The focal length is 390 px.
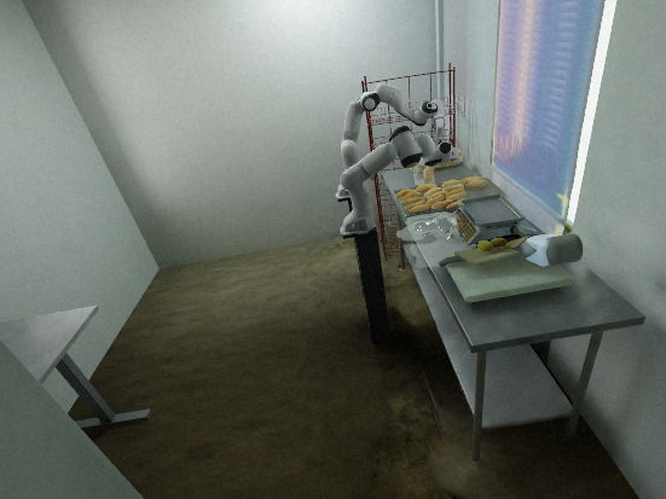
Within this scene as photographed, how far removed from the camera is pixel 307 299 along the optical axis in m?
3.491

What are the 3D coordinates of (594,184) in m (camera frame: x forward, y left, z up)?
(1.711, -1.163, 0.272)

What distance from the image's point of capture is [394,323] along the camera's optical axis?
2.978m

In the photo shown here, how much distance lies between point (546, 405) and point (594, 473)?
0.381m

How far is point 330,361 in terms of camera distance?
273.1 cm

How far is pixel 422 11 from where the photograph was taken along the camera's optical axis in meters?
3.541

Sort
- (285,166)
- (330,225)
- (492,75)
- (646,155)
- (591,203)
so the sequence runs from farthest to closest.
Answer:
(330,225)
(285,166)
(492,75)
(591,203)
(646,155)

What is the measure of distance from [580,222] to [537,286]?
0.514m

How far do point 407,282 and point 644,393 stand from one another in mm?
2053

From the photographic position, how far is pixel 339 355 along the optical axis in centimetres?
277.0

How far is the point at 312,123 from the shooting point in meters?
3.920

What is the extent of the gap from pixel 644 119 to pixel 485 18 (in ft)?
5.285

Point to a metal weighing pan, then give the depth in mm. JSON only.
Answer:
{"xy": [479, 206], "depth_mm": 2199}

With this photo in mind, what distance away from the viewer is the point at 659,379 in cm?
141.9

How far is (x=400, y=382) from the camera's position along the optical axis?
2.444 m

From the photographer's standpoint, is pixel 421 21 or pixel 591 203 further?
pixel 421 21

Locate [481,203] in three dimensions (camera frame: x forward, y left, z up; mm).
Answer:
(2222, -861, 240)

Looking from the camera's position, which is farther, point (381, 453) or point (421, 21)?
point (421, 21)
